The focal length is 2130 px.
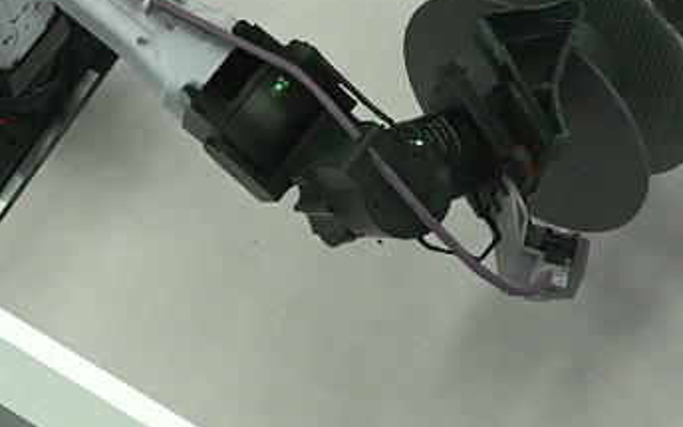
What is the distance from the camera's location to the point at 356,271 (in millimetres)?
1617

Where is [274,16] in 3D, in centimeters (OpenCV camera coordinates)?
(-5.3, -15.8, 170.4)

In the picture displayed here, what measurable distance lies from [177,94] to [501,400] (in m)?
0.43

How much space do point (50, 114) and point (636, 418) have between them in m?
0.52

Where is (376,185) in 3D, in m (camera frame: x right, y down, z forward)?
(0.020, -0.016, 1.215)

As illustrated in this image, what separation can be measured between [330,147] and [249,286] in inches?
15.52

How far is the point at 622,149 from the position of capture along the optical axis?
1375 mm

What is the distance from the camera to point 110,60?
1.71 metres

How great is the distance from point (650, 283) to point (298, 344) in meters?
0.27

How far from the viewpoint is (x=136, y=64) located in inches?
50.35

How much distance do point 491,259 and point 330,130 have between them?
1.202ft

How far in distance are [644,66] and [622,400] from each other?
274mm

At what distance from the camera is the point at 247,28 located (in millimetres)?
1266

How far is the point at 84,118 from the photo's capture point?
5.549 feet

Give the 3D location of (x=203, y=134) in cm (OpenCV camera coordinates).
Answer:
(-8.4, -4.8, 128.7)

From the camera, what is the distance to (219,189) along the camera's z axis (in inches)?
65.15

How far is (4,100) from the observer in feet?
5.46

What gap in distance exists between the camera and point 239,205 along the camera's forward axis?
5.406 ft
